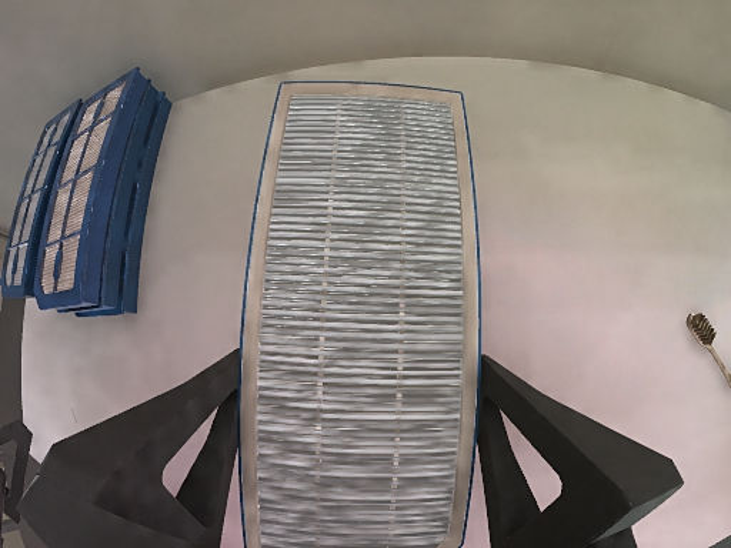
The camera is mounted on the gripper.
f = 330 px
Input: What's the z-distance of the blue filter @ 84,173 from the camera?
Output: around 7.0 inches
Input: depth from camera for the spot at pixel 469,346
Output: around 4.1 inches
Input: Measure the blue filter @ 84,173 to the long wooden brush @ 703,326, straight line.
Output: around 17.4 inches
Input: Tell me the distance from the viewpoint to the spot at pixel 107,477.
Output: around 1.4 inches
